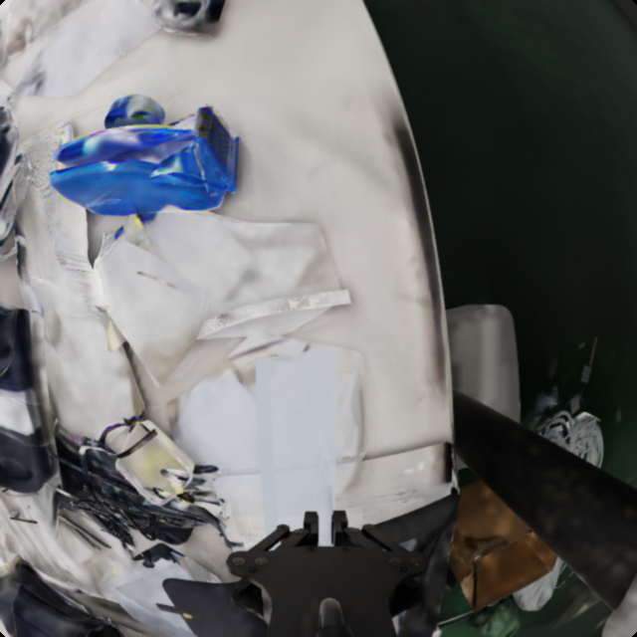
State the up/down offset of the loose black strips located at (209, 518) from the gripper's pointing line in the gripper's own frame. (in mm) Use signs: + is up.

-92

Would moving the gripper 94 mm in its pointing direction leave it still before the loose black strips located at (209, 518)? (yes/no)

yes

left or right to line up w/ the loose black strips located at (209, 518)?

left

